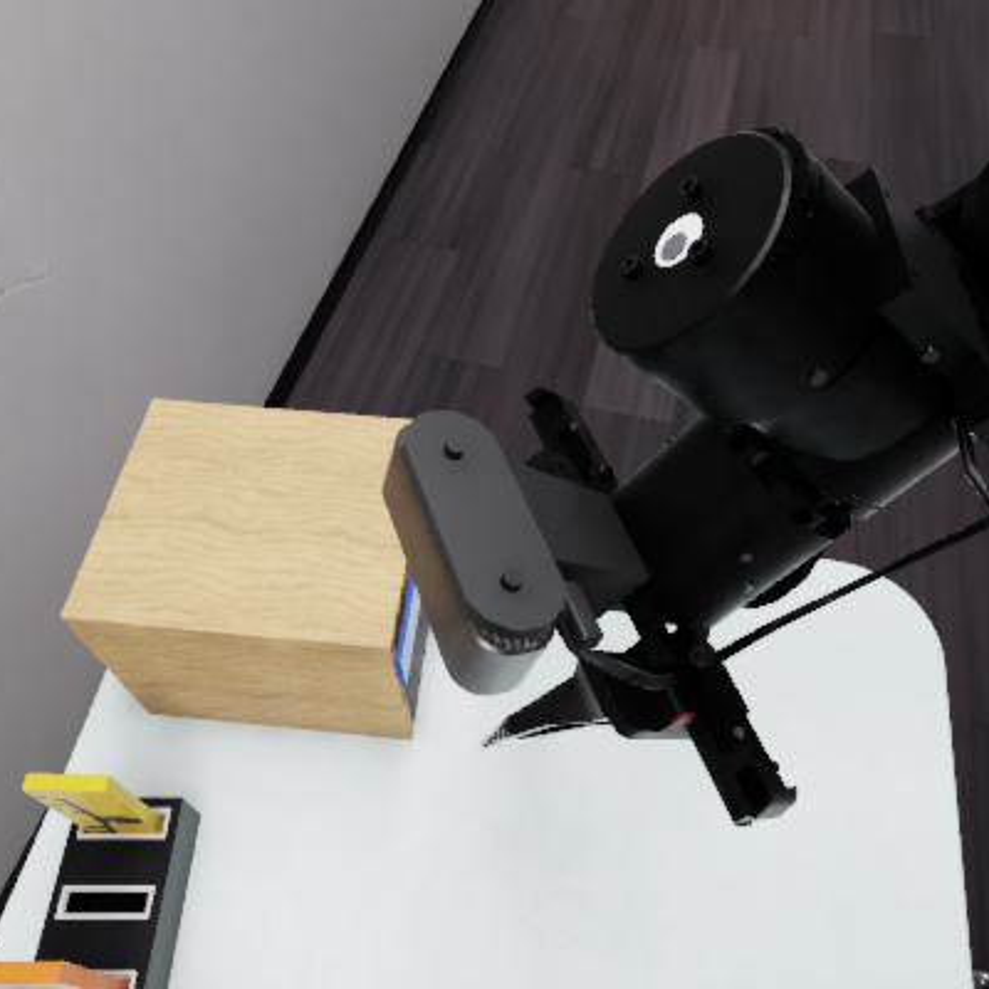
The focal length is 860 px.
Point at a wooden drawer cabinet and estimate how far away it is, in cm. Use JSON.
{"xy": [228, 567], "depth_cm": 38.5}
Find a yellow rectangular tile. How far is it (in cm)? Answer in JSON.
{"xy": [95, 794], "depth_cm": 35.3}
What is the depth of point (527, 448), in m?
1.403
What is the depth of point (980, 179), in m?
0.229
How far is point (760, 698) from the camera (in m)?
0.476
